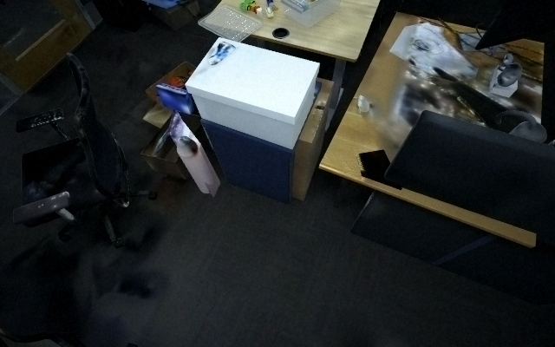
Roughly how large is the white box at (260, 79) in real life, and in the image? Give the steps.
True size: about 51.1 cm
Edge pixels: (201, 62), (308, 94)
Size in pixels = sqrt((308 - 201)^2 + (94 - 62)^2) = 112 px
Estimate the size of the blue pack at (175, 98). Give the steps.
True size: about 18.8 cm
Edge pixels: (158, 93), (192, 103)
Size in pixels = sqrt((192 - 158)^2 + (103 - 93)^2) = 35 px
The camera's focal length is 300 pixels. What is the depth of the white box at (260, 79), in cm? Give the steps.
Depth = focal length * true size / size in pixels = 300 * 51.1 / 112 = 136.9 cm
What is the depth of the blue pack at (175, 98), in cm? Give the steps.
Depth = focal length * true size / size in pixels = 300 * 18.8 / 35 = 161.1 cm
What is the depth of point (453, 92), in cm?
153.8
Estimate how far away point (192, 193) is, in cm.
213.2
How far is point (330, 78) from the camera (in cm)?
263.9
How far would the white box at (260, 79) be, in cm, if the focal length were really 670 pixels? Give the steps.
Depth = focal length * true size / size in pixels = 670 * 51.1 / 112 = 305.7 cm
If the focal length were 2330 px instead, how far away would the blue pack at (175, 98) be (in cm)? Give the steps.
Depth = focal length * true size / size in pixels = 2330 * 18.8 / 35 = 1251.5 cm
